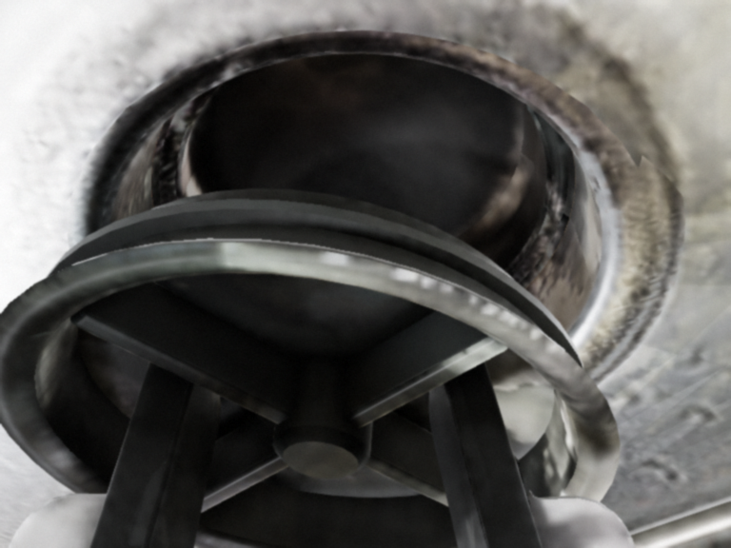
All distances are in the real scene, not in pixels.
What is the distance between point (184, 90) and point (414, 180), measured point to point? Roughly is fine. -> 8 cm
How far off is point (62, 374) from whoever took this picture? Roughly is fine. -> 11 cm
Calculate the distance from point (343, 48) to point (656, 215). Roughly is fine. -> 6 cm
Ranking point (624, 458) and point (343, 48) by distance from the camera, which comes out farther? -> point (624, 458)
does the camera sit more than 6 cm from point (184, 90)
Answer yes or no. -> yes
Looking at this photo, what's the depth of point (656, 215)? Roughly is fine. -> 12 cm
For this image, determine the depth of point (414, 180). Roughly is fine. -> 18 cm
